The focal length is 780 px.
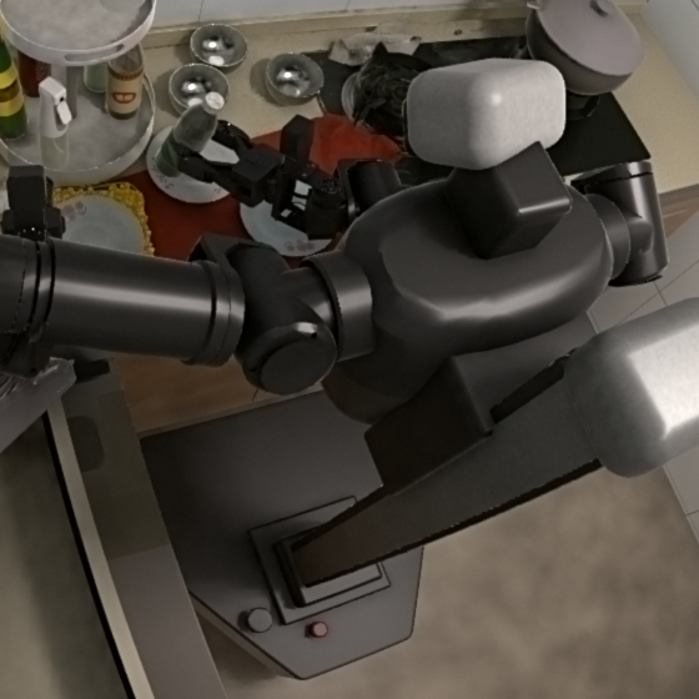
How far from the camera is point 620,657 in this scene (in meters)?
2.042

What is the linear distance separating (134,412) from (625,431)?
1340mm

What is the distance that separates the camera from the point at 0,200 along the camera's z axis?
45.48 inches

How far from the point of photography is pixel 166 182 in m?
1.271

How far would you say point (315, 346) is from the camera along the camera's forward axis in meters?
0.671

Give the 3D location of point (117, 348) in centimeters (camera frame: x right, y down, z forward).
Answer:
(-18.7, 0.4, 61.4)

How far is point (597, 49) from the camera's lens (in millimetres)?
1426

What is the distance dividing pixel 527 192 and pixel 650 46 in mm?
1474

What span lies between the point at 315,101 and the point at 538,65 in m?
0.817

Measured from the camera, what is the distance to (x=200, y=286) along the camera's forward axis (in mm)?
635

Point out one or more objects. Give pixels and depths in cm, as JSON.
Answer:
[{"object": "grey pot lid", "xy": [615, 39], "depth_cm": 143.9}, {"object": "green yellow oyster sauce bottle", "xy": [11, 109], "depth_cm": 113.3}]

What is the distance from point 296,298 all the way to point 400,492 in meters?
0.340

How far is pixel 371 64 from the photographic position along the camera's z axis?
146.6 cm

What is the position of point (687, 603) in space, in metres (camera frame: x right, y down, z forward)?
(1.001, 0.815, 2.157)

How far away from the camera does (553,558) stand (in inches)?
83.07
